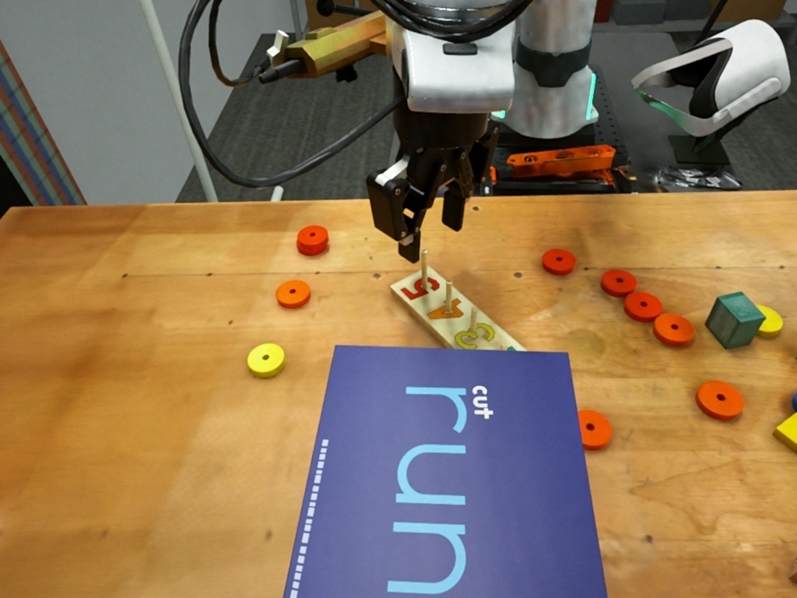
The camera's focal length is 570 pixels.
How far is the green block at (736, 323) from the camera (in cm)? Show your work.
Physical size ≈ 5.1 cm
Edges: (715, 301), (752, 340)
Size in pixels = √((752 - 715)² + (340 - 301)²) = 54 px
Depth = focal length × physical size / size in pixels = 570 × 5.1 / 54 = 53.8 cm
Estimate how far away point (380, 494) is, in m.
0.34
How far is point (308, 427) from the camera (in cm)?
51.8
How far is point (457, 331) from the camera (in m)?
0.57
